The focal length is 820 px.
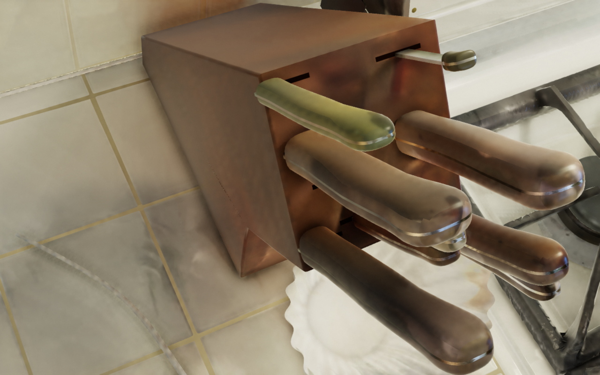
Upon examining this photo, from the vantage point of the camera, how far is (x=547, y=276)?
1.167 ft

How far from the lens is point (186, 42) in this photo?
1.876 feet

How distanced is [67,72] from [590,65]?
1.567ft

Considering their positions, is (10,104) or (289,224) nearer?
(289,224)

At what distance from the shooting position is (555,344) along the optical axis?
612 mm

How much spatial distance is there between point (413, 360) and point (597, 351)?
6.02 inches

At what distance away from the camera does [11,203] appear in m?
0.611

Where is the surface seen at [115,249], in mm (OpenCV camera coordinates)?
(-136, 46, 604)

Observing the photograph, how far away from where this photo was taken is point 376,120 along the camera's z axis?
1.083 feet

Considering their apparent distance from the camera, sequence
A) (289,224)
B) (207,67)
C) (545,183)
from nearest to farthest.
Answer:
1. (545,183)
2. (289,224)
3. (207,67)

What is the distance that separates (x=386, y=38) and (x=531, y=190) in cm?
13.2

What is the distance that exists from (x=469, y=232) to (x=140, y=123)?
0.346 m

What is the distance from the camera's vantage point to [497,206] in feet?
2.352

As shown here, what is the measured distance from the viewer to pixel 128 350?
56.8cm

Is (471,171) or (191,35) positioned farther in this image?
(191,35)

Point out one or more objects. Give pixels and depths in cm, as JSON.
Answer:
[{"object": "white cord", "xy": [175, 364], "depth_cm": 56.0}, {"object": "knife", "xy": [470, 346], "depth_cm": 32.4}]

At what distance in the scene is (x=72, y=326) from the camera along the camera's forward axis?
0.571 metres

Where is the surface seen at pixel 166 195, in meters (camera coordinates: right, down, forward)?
(-0.103, 0.006, 0.631)
